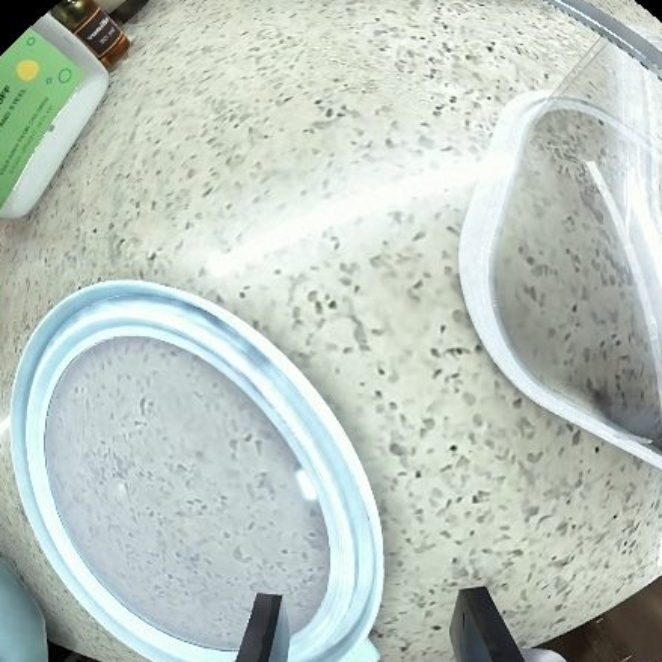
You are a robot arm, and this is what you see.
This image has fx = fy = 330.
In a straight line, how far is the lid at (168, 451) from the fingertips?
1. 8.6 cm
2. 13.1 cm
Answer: 1. 8.6 cm
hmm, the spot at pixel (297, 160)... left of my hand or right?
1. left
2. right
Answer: 1. left
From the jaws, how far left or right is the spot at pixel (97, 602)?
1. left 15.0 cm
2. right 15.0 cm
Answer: 1. left 15.0 cm
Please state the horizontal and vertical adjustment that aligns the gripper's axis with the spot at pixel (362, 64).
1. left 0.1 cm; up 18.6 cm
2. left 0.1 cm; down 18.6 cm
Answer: 1. left 0.1 cm; up 18.6 cm
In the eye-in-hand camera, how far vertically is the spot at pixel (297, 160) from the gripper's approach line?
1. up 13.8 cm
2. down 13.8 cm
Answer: 1. up 13.8 cm
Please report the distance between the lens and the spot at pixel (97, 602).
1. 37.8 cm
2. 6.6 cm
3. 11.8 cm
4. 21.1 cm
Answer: 3. 11.8 cm
